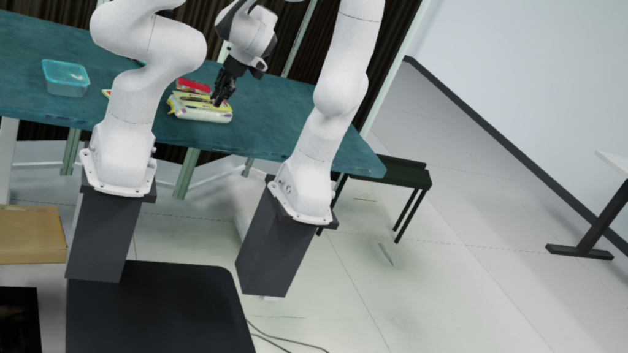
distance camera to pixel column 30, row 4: 207cm.
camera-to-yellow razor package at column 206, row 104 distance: 184cm.
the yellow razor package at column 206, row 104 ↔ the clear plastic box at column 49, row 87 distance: 46cm.
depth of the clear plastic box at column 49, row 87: 161cm.
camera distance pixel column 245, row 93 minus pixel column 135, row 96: 88cm.
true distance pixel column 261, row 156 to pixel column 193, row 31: 61cm.
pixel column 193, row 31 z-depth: 129cm.
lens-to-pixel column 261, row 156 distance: 184cm.
